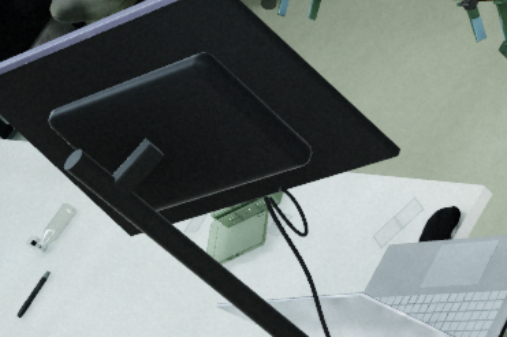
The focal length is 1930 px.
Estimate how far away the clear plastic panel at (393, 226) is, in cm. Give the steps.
Real span ≈ 10.6 cm
Endpoints: (377, 242), (419, 203)
Apparent span = √((419 - 377)² + (242 - 203)²) = 57 px
Distance from the camera = focal length × real span / apparent span = 1930 × 10.6 / 57 = 358.9 cm
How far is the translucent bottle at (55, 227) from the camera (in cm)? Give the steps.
Real span ≈ 10.2 cm
Endpoints: (45, 242), (71, 206)
Apparent span = √((71 - 45)² + (242 - 206)²) = 44 px
Distance from the camera = focal length × real span / apparent span = 1930 × 10.2 / 44 = 447.4 cm
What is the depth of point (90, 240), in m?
4.368
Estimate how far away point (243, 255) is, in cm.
386.2
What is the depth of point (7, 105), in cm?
285.6
